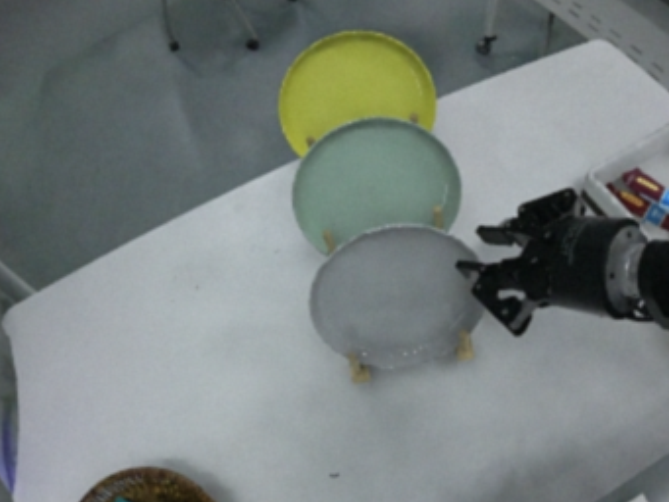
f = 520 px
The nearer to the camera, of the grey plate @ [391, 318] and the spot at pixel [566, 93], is the grey plate @ [391, 318].
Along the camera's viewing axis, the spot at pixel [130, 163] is 2.05 m out.
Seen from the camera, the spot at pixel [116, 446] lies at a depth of 0.61 m.
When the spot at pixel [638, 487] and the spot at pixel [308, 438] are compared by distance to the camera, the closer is the spot at pixel [308, 438].
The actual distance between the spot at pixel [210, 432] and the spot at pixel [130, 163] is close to 1.72 m.
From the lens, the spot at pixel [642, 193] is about 0.60 m away.
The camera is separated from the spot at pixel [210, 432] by 0.59 m.
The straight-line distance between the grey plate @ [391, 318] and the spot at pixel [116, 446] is 0.40 m.
